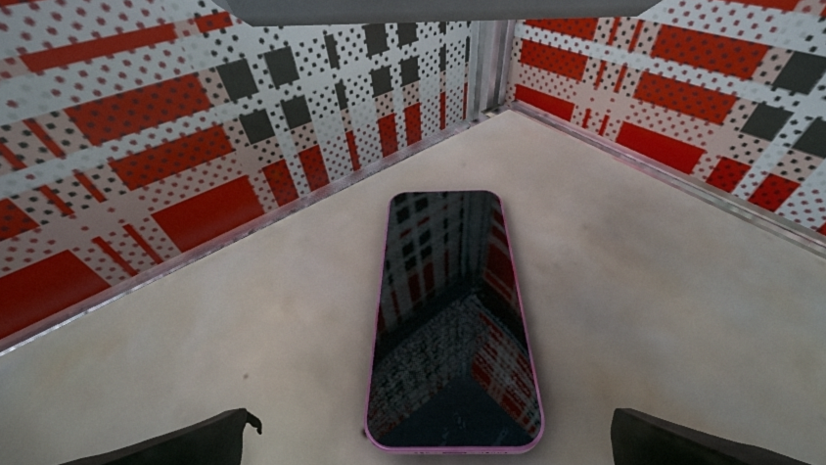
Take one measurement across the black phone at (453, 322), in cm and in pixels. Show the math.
Physical size ≈ 7.1 cm
Opposite edges: (375, 322), (525, 322)
Apparent size = 525 − 375 = 150 px
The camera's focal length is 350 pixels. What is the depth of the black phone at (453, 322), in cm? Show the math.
Distance = focal length × physical size ÷ apparent size = 350 × 7.1 ÷ 150 = 16.6 cm
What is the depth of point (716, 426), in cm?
14.3
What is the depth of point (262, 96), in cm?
24.8
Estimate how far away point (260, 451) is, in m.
0.141
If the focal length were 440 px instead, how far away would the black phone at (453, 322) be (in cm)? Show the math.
Distance = focal length × physical size ÷ apparent size = 440 × 7.1 ÷ 150 = 20.8 cm
